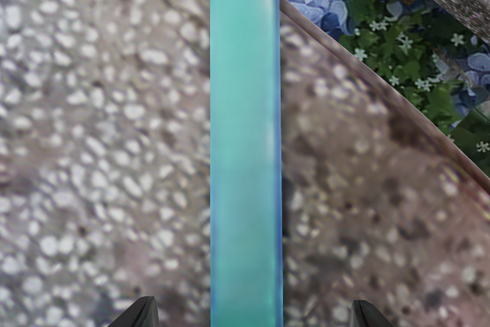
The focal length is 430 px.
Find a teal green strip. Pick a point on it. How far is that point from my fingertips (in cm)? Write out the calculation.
Where the fingertips would meet: pixel (249, 325), depth ≈ 9.1 cm
Teal green strip: pixel (245, 109), depth ≈ 10.1 cm
Ahead = object depth - fingertip depth = 10.1 - 9.1 = 1.0 cm
Right of the fingertips ≈ -0.1 cm
Down from the fingertips ≈ -4.6 cm
Total distance = √(ahead² + right² + down²) = √(1.0² + (-0.1)² + (-4.6)²) = 4.7 cm
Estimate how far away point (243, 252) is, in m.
0.099
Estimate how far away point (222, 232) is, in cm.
9.9
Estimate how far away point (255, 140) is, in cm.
10.1
